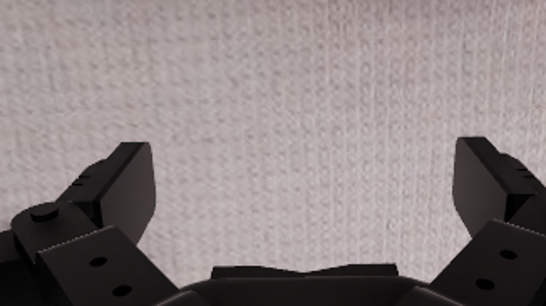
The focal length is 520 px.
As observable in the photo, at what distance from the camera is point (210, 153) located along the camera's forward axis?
11.46 inches

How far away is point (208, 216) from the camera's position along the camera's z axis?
307 mm

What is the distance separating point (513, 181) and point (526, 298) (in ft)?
0.163

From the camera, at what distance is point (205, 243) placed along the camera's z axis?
0.314 metres

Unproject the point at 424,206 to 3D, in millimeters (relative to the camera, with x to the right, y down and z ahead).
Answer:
(87, 30, 296)

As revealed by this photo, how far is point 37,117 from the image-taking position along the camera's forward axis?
0.289 m

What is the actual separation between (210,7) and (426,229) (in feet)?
0.571

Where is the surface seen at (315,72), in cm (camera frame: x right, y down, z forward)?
(2.3, -4.3, 26.9)

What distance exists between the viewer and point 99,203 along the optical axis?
0.113 meters

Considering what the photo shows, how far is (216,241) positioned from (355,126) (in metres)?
0.106

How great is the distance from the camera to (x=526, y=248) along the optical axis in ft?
0.261

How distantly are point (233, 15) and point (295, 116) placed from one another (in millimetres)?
62

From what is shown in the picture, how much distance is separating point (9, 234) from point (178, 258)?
213 millimetres

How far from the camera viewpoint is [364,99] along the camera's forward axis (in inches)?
10.77

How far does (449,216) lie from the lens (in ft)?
0.978

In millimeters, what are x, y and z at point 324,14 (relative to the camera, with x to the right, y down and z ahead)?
(26, -71, 257)

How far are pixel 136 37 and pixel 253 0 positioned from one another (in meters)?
0.064

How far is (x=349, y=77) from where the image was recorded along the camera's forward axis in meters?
0.269
